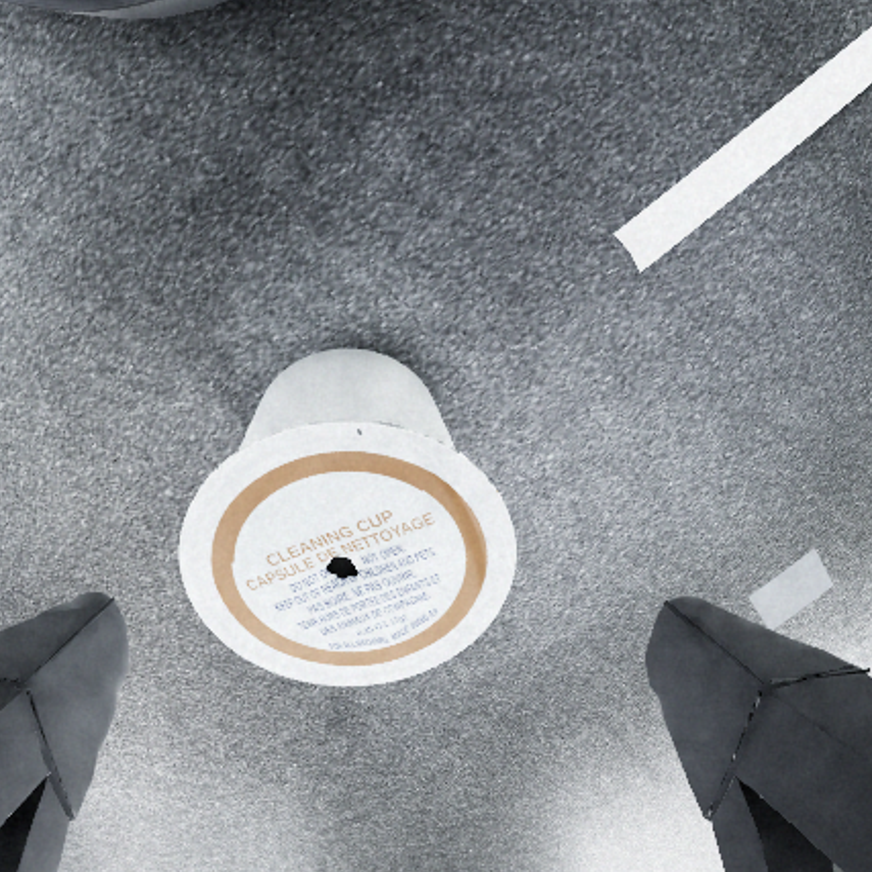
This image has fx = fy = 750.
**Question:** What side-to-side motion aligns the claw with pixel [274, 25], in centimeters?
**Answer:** Left 1.9 centimeters

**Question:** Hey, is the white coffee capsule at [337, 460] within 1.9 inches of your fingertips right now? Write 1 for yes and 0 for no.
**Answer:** 1

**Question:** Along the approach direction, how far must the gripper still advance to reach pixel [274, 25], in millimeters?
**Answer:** Around 62 millimeters

